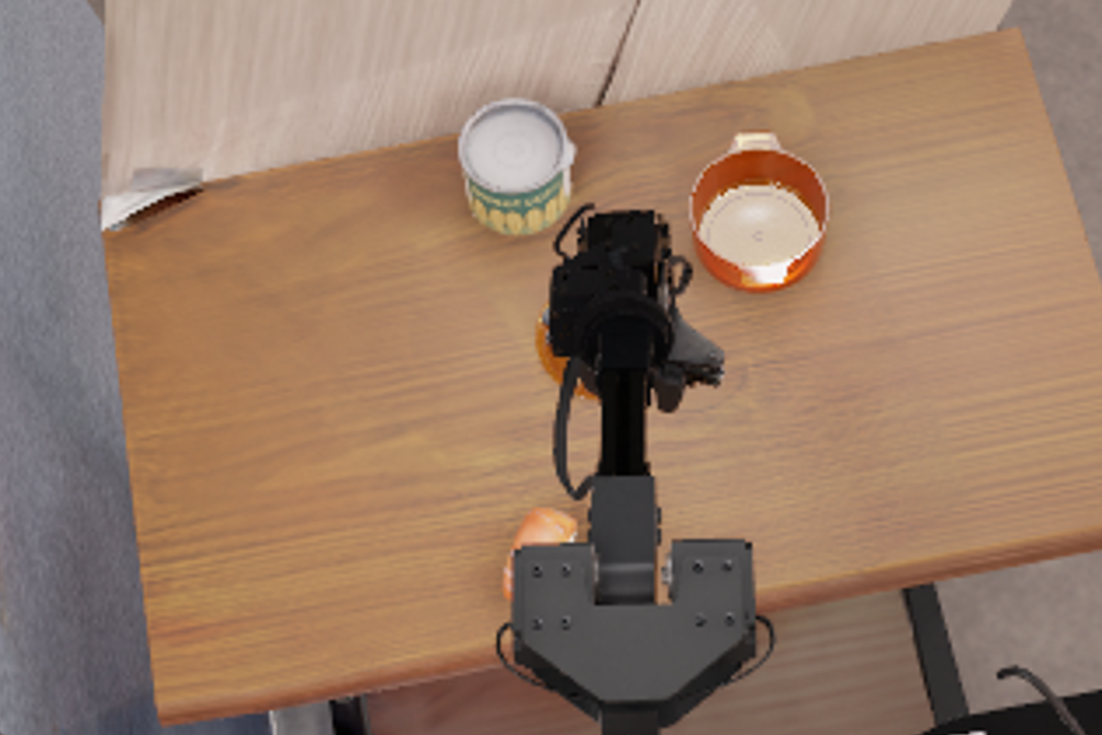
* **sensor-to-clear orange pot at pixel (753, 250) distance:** 157 cm
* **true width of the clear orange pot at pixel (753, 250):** 9 cm
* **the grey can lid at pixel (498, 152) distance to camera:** 156 cm
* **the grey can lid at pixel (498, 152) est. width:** 7 cm
